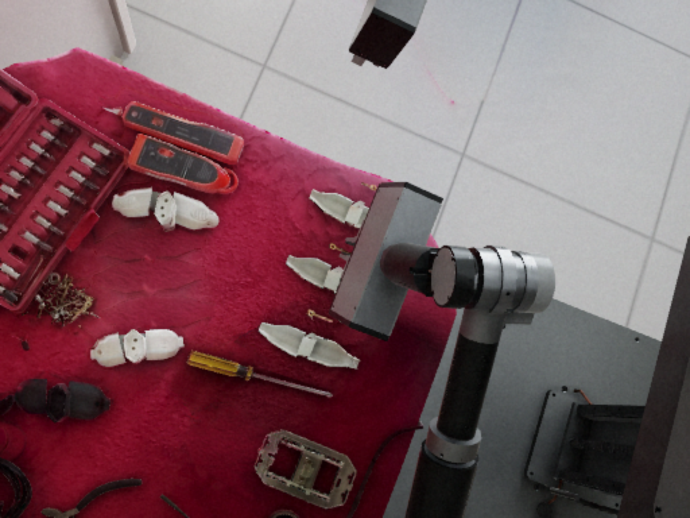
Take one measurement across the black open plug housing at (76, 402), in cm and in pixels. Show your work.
Actual size ≈ 10.4 cm
Endpoints: (14, 399), (110, 404)
Size in pixels = sqrt((110 - 14)^2 + (404 - 399)^2) = 96 px
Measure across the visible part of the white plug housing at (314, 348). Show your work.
Actual size ≈ 12.7 cm
Endpoints: (258, 331), (358, 362)
Size in pixels = sqrt((358 - 258)^2 + (362 - 331)^2) = 105 px
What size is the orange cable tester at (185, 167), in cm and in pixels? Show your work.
Actual size ≈ 13.3 cm
Endpoints: (130, 149), (237, 185)
Size in pixels = sqrt((237 - 130)^2 + (185 - 149)^2) = 113 px
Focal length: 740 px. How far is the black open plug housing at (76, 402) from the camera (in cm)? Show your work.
Distance from the camera = focal length * actual size / size in pixels = 740 * 10.4 / 96 = 80.2 cm
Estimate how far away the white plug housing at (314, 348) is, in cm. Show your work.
Distance from the camera = focal length * actual size / size in pixels = 740 * 12.7 / 105 = 89.5 cm
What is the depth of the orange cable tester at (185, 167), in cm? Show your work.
Distance from the camera = focal length * actual size / size in pixels = 740 * 13.3 / 113 = 87.1 cm
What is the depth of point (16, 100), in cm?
87.6
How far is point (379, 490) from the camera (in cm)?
88.7
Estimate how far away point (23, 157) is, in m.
0.872
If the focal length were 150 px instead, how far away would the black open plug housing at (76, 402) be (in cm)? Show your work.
Distance from the camera = focal length * actual size / size in pixels = 150 * 10.4 / 96 = 16.2 cm
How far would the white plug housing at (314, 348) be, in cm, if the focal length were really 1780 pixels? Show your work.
Distance from the camera = focal length * actual size / size in pixels = 1780 * 12.7 / 105 = 215.3 cm
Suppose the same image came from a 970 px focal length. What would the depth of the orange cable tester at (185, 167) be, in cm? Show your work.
Distance from the camera = focal length * actual size / size in pixels = 970 * 13.3 / 113 = 114.2 cm
